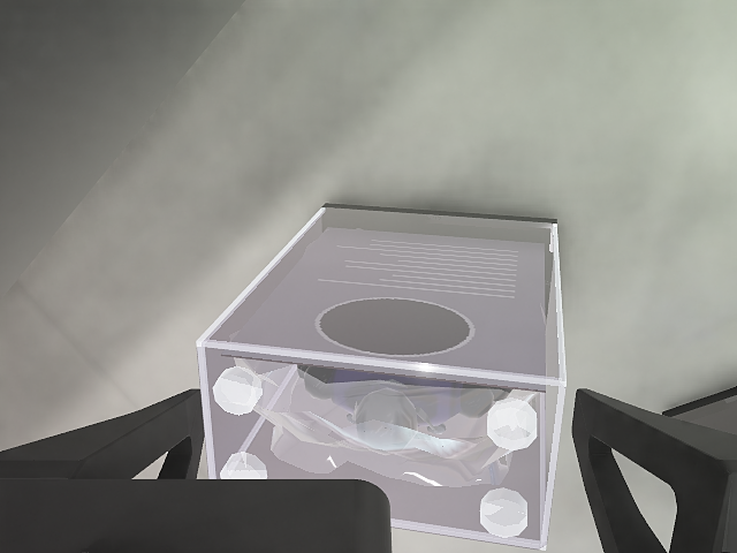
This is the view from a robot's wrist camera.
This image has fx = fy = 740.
Compare the depth of the case near (433, 309) and pixel (48, 489). Which is farther?
Answer: the case near (433, 309)
Compare the depth of pixel (306, 538) and pixel (35, 216). Which is farther?
Answer: pixel (35, 216)
Compare the depth of pixel (78, 468) and pixel (63, 54). Which is farther?
Answer: pixel (63, 54)
Give the depth of pixel (89, 10) relative to the camera. In mm, please.
Answer: approximately 138 mm
Estimate the distance between the camera and pixel (690, 497). In mm, please.
Answer: approximately 135 mm
